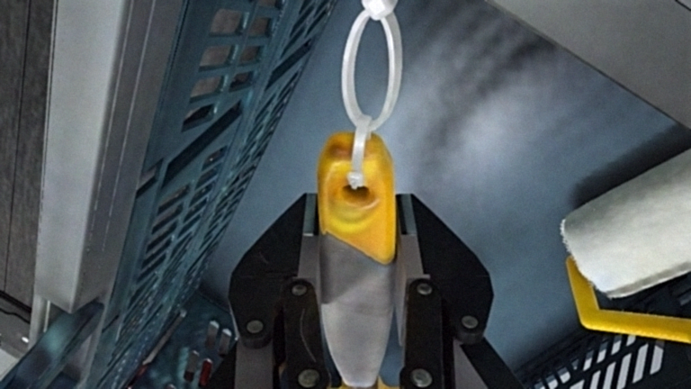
(1) What's the z-distance of the paint roller at (x=598, y=238) from the camera? Round it. Spell it out.
Solution: nineteen centimetres
(2) What's the range from the camera to the scraper at (x=364, y=169)? Round it. Spell it out.
Solution: twelve centimetres
(3) The surface at (x=407, y=320) closer than the surface at (x=487, y=239)?
Solution: yes
